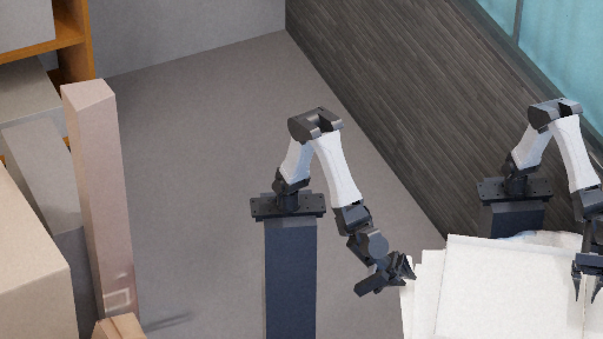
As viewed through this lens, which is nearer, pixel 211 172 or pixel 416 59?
pixel 416 59

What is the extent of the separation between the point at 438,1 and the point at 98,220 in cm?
124.1

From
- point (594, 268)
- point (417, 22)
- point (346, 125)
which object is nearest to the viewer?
point (594, 268)

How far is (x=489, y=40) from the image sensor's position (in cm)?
453.4

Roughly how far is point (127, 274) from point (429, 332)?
103.4 centimetres

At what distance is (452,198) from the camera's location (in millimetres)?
5047

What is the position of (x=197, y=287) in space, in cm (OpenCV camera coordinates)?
(-33.4, 38.0, 503.8)

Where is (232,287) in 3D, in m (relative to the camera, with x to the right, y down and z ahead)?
(-0.221, 0.380, 5.039)

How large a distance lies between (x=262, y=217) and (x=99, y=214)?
47.0cm

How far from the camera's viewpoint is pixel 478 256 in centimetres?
403.1

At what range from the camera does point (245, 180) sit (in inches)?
213.34

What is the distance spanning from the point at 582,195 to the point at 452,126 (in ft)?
3.75

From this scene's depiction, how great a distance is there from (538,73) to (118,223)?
1.24 m

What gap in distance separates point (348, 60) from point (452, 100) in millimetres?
796

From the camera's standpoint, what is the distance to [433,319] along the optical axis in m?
3.87

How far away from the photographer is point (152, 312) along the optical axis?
4.96m

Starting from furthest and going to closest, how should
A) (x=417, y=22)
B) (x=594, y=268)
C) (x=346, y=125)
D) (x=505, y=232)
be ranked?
(x=346, y=125) > (x=417, y=22) > (x=505, y=232) > (x=594, y=268)

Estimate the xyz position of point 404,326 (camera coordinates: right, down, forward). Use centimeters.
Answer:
(25.3, 38.6, 385.4)

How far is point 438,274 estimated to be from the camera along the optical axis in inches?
156.83

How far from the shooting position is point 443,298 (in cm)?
391.7

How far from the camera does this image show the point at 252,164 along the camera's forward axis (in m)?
5.48

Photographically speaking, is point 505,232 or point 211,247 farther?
point 211,247

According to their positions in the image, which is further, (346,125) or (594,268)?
(346,125)
